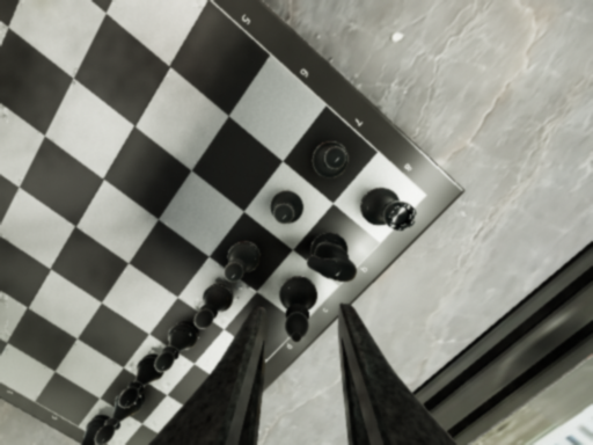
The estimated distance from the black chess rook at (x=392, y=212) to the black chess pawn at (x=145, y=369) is 15.5 cm.
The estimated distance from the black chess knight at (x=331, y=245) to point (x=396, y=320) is 8.2 cm.
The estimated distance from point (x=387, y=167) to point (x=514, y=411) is 19.3 cm.
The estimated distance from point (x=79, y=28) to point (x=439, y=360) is 26.4 cm.
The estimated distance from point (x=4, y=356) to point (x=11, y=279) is 5.6 cm.
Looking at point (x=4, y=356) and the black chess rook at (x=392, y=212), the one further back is point (x=4, y=356).
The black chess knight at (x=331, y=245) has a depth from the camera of 10.2 cm.
